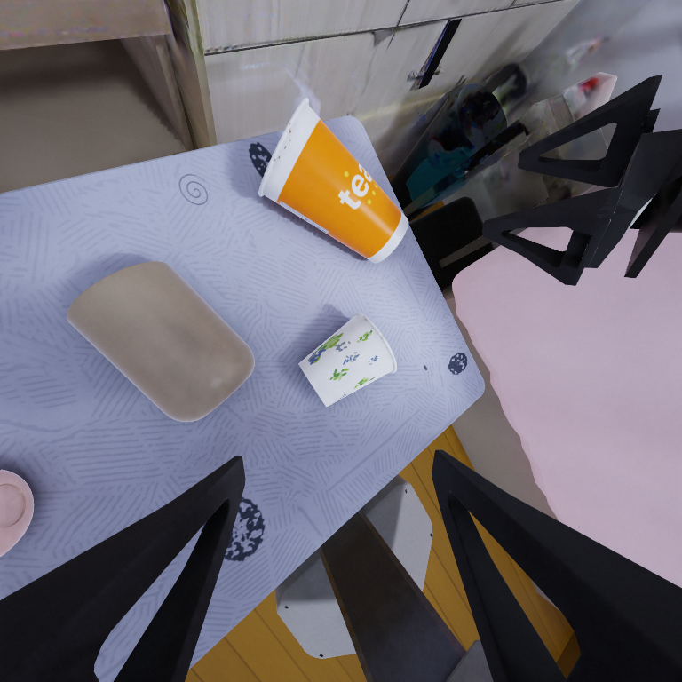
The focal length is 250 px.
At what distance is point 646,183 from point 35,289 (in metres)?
0.42

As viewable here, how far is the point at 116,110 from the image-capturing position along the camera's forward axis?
1.841 ft

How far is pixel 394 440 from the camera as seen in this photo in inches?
12.22

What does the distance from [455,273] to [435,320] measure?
823 mm

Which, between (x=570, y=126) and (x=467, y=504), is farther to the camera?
(x=570, y=126)

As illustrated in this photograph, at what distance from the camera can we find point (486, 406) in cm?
102.9

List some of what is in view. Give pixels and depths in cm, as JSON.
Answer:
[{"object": "white paper cup", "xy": [326, 370], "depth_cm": 22.9}, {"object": "taupe cylindrical container", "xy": [144, 326], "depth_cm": 16.1}, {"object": "orange paper cup", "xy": [358, 205], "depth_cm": 23.2}]

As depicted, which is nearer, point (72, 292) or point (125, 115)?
point (72, 292)

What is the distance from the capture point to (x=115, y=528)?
21.0 cm

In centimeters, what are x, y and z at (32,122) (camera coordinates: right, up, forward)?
(-63.0, 44.5, 51.1)

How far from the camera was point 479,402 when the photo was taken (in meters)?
1.05

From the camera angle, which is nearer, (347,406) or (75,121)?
(347,406)

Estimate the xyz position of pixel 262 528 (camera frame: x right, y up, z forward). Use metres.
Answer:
(-0.079, -0.189, 0.252)

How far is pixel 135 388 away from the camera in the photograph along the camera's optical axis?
0.22m

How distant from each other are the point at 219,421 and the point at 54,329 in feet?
0.49

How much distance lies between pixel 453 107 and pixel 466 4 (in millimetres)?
249

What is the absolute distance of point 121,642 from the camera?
209 mm

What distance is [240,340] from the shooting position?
20.4 cm
